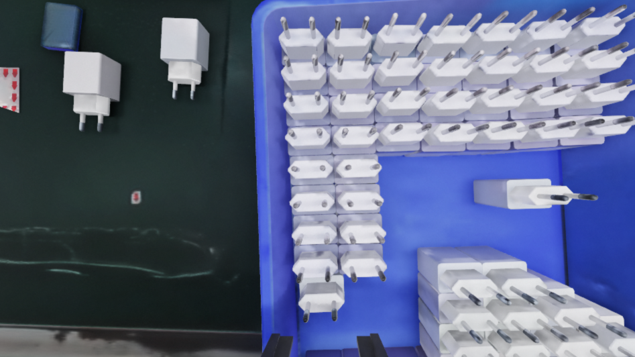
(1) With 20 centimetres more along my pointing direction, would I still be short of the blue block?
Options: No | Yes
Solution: No
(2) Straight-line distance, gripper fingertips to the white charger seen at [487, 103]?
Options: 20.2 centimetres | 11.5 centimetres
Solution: 20.2 centimetres
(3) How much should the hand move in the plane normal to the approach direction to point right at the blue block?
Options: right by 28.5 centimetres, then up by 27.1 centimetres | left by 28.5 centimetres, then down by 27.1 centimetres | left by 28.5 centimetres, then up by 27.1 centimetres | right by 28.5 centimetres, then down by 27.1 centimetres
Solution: left by 28.5 centimetres, then up by 27.1 centimetres
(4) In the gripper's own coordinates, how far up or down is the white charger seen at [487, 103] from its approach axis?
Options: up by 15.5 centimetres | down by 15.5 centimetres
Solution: up by 15.5 centimetres
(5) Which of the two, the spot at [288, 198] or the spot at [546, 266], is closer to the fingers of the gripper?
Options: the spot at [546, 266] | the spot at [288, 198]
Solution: the spot at [288, 198]
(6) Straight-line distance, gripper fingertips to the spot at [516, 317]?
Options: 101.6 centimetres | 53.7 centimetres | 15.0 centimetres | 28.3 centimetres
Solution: 15.0 centimetres
